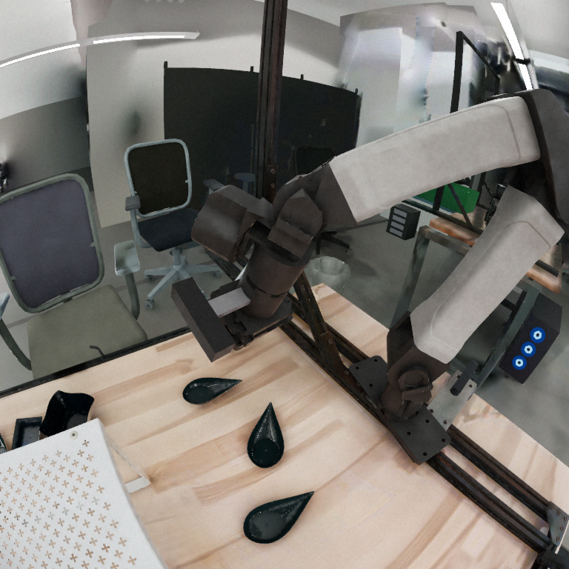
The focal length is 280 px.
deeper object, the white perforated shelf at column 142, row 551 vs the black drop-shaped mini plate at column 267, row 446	the black drop-shaped mini plate
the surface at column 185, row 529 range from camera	22.7 cm
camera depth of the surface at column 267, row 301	30.8 cm
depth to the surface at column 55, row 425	29.0 cm
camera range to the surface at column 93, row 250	104.6 cm
